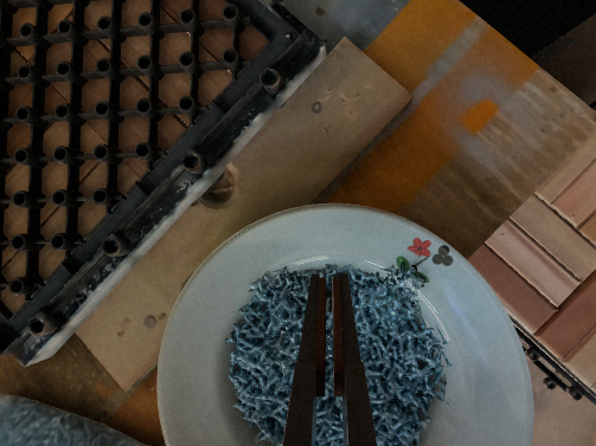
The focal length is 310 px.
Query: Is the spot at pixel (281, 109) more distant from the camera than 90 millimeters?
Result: yes
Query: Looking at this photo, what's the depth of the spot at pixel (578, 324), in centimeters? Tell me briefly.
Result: The camera is separated from the spot at pixel (578, 324) by 35.6 centimeters.
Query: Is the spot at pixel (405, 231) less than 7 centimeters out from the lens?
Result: no
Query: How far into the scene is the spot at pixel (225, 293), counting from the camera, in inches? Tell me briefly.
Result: The camera is separated from the spot at pixel (225, 293) by 7.8 inches.
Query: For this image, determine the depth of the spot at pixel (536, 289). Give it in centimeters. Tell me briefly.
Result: In this image, the depth of the spot at pixel (536, 289) is roughly 37.0 centimeters.
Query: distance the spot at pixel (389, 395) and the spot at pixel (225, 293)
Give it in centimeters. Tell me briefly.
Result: The spot at pixel (389, 395) and the spot at pixel (225, 293) are 12.3 centimeters apart.
